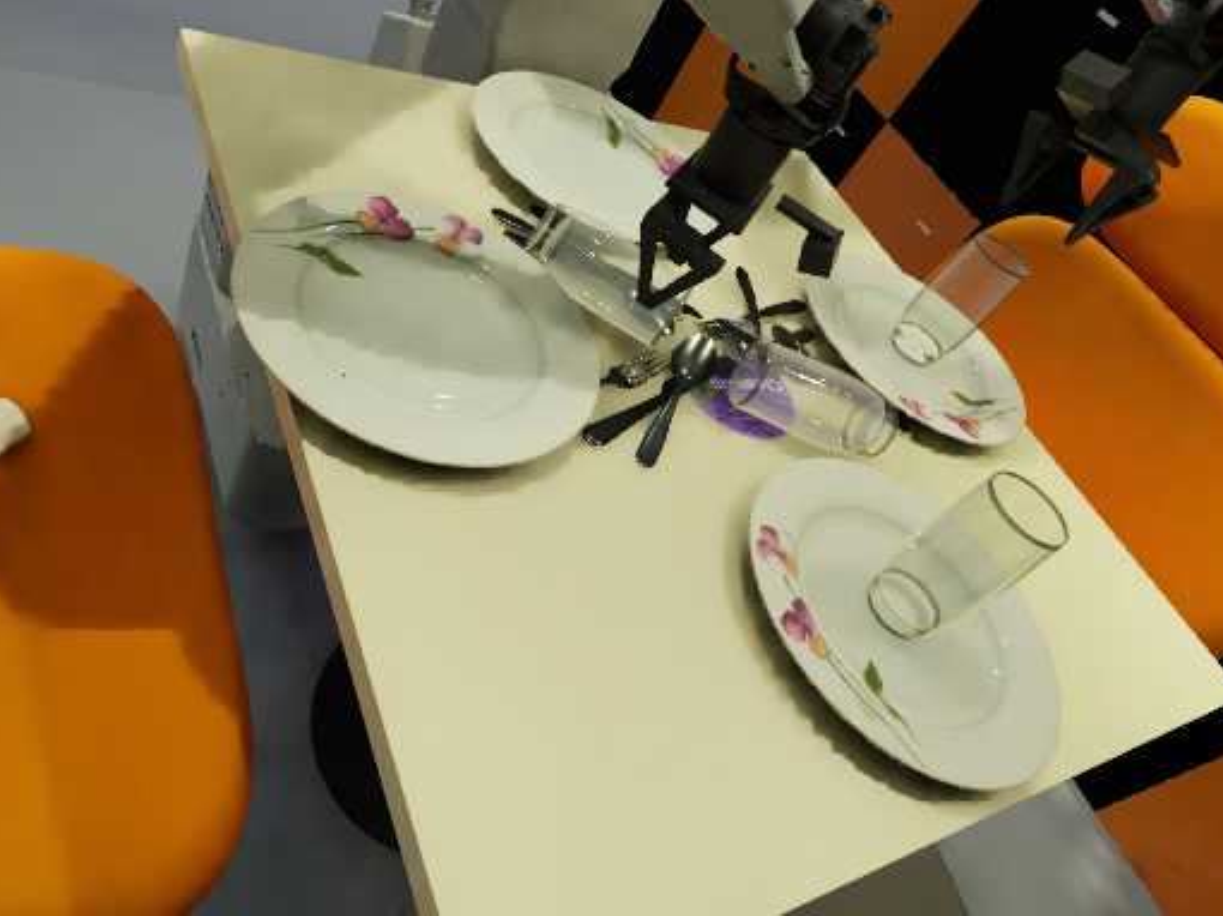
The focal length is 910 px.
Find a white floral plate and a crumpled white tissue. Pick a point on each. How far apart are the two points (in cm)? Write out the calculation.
White floral plate: at (430, 365), depth ≈ 64.0 cm
Crumpled white tissue: at (5, 420), depth ≈ 77.2 cm
Offset in the image plane ≈ 38.0 cm
Depth offset = 77.2 − 64.0 = 13.2 cm
Straight-line distance = √(offset in the image plane² + depth offset²) = √(38.0² + 13.2²) = 40.2 cm
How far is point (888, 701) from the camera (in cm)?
61.8
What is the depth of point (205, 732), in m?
0.682
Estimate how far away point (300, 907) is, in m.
1.098
